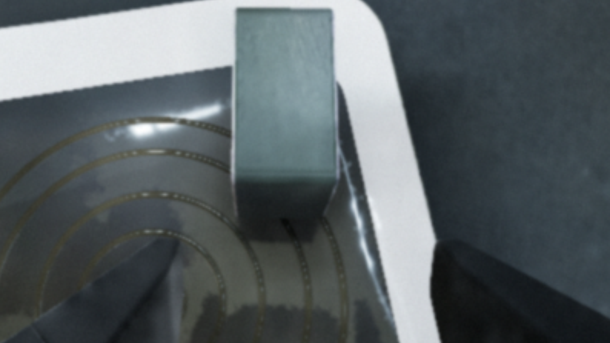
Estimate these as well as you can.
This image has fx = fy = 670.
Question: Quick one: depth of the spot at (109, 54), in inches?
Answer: The spot at (109, 54) lies at roughly 6.7 in from the camera.

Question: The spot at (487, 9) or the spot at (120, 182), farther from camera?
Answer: Out of the spot at (487, 9) and the spot at (120, 182), the one further from the camera is the spot at (487, 9).

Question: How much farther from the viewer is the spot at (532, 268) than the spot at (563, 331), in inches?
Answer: Relative to the spot at (563, 331), the spot at (532, 268) is further back by 4.9 in.

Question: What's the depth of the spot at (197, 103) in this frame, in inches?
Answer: The depth of the spot at (197, 103) is 6.7 in.

